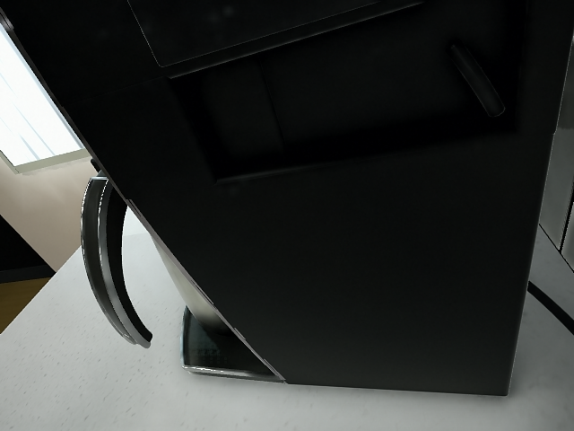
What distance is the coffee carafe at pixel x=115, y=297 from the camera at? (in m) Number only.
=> 0.212
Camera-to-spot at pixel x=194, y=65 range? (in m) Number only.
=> 0.122
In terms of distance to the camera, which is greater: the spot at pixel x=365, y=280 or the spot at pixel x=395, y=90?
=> spot at pixel x=365, y=280
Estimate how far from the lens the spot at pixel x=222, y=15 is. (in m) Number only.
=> 0.109
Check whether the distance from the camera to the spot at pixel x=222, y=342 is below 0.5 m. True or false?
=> true
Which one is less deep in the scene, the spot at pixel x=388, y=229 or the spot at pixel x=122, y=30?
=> spot at pixel x=122, y=30
